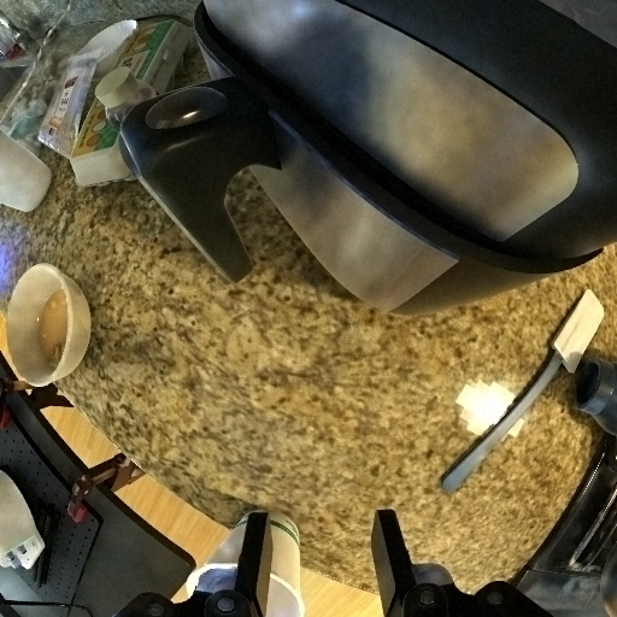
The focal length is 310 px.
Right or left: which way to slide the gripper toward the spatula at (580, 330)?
I'm going with right.
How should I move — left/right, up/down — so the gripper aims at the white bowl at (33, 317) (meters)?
The offset is 0.341 meters left and 0.049 meters up.
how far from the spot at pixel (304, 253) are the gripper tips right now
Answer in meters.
Approximately 0.234 meters.
